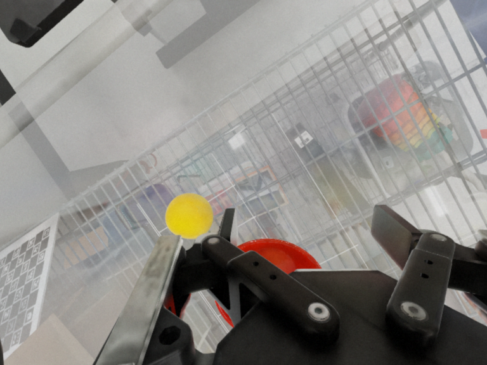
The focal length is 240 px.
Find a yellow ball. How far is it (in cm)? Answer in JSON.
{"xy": [194, 222], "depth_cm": 32.7}
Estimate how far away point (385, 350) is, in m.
0.063
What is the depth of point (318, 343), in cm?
6.4
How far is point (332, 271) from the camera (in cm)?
9.3
